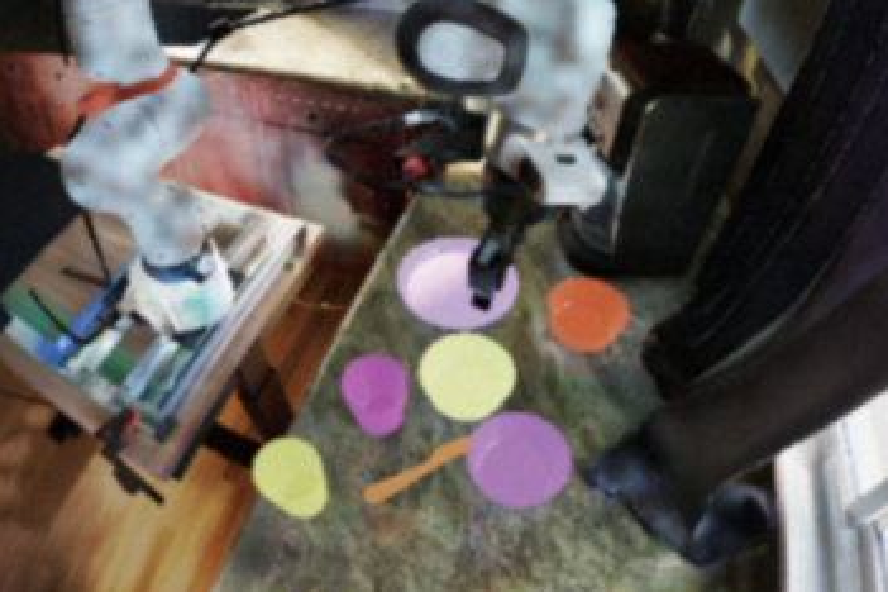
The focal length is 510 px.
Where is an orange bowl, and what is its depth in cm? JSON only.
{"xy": [593, 312], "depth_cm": 78.1}
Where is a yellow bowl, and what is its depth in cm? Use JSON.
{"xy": [471, 375], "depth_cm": 66.4}
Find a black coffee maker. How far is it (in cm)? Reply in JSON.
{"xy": [702, 110], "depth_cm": 64.3}
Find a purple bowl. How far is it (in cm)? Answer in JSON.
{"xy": [509, 441], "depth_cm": 59.6}
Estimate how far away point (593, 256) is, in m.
0.837
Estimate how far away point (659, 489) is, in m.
0.557
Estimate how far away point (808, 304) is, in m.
0.438
